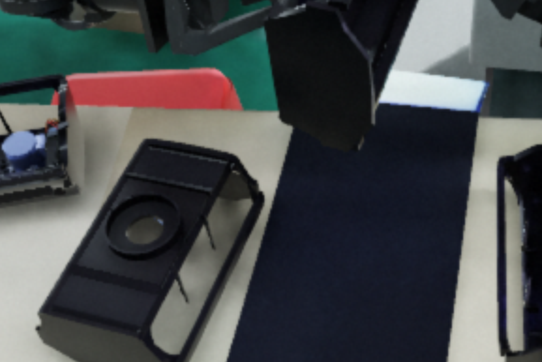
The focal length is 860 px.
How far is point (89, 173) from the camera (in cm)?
78.4
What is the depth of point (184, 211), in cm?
67.1
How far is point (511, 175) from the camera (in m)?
0.70
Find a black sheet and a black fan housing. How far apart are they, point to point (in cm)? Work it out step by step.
Black sheet: at (396, 212), depth ~ 73.4 cm
Black fan housing: at (319, 32), depth ~ 46.7 cm
Offset in the image plane ~ 10.2 cm
Depth offset = 73.4 - 46.7 = 26.7 cm
Distance = sqrt(offset in the image plane**2 + depth offset**2) = sqrt(10.2**2 + 26.7**2) = 28.6 cm
